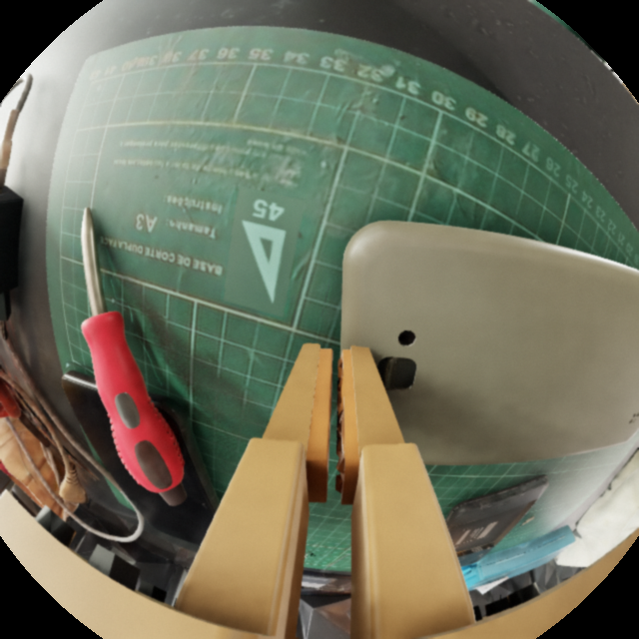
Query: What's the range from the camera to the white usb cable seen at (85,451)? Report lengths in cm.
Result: Around 11.5 cm
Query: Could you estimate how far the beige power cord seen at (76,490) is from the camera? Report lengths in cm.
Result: Around 12.1 cm
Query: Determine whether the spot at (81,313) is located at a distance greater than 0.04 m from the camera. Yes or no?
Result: Yes
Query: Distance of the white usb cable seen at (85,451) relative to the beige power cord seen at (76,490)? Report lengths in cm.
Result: Around 7.0 cm
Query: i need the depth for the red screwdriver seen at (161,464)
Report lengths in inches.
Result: Around 2.5 in
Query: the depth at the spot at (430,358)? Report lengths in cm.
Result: Around 6.1 cm
